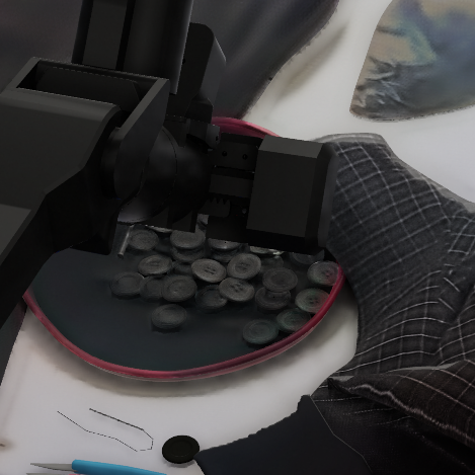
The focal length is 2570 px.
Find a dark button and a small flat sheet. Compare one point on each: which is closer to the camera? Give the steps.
Dark button: pixel (324, 269), depth ≈ 180.3 cm
Small flat sheet: pixel (434, 37), depth ≈ 198.3 cm
Compare the depths: 180.3 < 198.3
Closer: dark button
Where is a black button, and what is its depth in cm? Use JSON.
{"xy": [174, 446], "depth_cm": 168.7}
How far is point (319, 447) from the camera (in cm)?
164.7
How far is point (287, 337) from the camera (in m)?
1.739
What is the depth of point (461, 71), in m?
1.959
